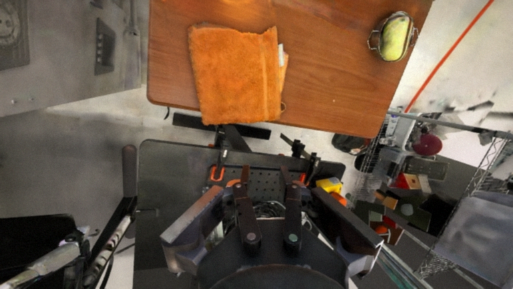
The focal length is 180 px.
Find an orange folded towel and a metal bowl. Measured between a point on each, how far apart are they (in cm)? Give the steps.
Orange folded towel: pixel (224, 79), depth ≈ 35.9 cm
Metal bowl: pixel (375, 51), depth ≈ 42.6 cm
Gap in the image plane ≈ 35.0 cm
Depth gap = 42.6 − 35.9 = 6.7 cm
Straight-line distance = √(gap in the image plane² + depth gap²) = √(35.0² + 6.7²) = 35.6 cm
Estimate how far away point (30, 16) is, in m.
0.276
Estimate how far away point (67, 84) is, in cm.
38.0
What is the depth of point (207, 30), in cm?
32.4
